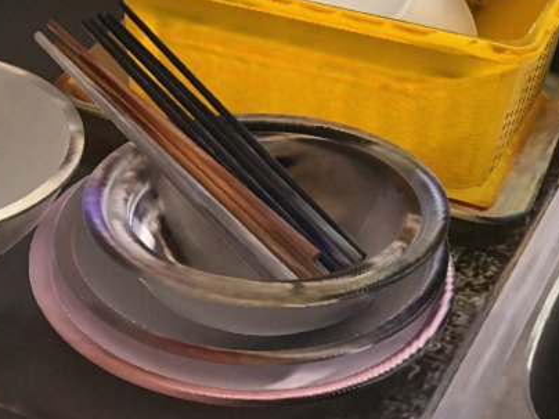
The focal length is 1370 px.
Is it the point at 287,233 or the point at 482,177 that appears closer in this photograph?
the point at 287,233

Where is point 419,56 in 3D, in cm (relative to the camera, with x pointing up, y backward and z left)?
(8.9, -79.5, -8.2)

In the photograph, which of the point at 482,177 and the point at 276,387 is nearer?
the point at 276,387

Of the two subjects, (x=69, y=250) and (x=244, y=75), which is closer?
(x=69, y=250)

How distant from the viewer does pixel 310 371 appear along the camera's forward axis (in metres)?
0.704

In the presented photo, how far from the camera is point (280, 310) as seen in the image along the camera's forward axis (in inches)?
25.81

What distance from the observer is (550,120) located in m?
0.914

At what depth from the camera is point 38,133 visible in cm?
81.3

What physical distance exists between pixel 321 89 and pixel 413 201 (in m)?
0.141

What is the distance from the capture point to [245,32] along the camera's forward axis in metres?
0.827

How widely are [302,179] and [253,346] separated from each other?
113 mm

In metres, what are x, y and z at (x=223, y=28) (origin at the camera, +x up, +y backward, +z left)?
(0.110, -0.831, 0.034)

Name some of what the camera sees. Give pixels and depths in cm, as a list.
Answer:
- black chopstick (227, 147): 76.3 cm

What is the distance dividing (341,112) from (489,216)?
0.360ft

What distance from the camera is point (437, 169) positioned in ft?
2.740

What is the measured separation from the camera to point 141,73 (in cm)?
78.7

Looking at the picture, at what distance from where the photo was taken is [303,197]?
29.44 inches

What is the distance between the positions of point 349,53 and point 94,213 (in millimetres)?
200
